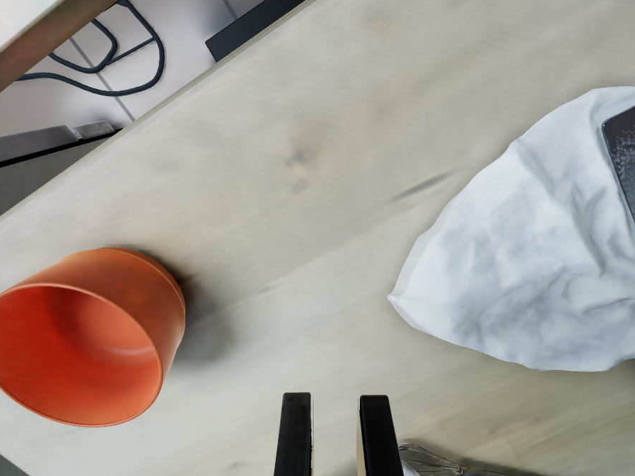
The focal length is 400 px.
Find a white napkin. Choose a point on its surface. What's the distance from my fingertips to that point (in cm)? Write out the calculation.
Where the fingertips would meet: pixel (336, 421), depth ~ 10.6 cm
White napkin: pixel (586, 297), depth ~ 20.1 cm
Ahead = object depth - fingertip depth = 20.1 - 10.6 = 9.5 cm
Right of the fingertips ~ 12.8 cm
Down from the fingertips ~ -2.7 cm
Straight-line distance = sqrt(ahead**2 + right**2 + down**2) = sqrt(9.5**2 + 12.8**2 + (-2.7)**2) = 16.2 cm
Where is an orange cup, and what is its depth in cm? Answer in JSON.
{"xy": [114, 355], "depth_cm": 21.4}
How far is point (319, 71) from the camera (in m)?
0.163
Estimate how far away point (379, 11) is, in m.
0.154
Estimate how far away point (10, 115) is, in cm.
100.6
